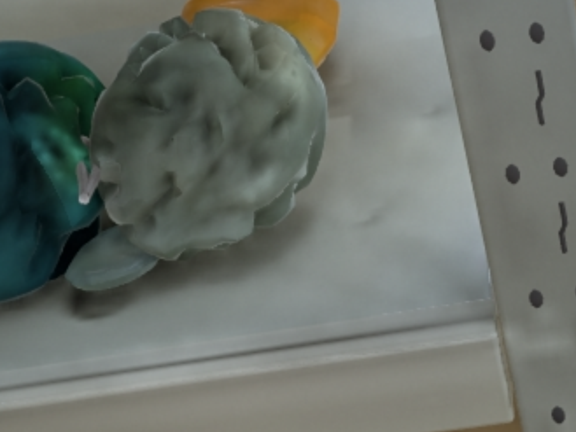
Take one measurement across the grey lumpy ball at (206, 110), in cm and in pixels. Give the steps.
Actual span ≈ 10.9 cm
Endpoints: (189, 258), (218, 7)
Apparent span = sqrt((218 - 189)^2 + (258 - 7)^2) = 253 px
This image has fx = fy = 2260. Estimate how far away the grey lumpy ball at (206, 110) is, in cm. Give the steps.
Depth = focal length * actual span / apparent span = 2260 * 10.9 / 253 = 97.4 cm
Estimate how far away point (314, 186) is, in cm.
101.8
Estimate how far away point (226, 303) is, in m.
0.955
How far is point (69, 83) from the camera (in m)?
1.005
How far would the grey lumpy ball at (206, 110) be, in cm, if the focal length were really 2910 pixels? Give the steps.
Depth = focal length * actual span / apparent span = 2910 * 10.9 / 253 = 125.4 cm
